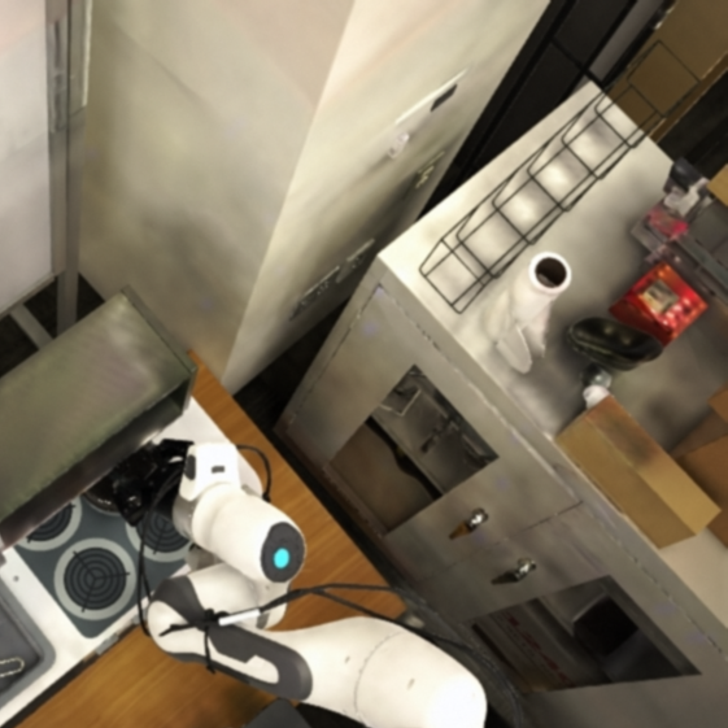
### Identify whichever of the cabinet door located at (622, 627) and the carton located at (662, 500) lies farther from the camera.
The cabinet door lies farther out.

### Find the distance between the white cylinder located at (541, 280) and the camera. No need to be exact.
Around 5 feet.

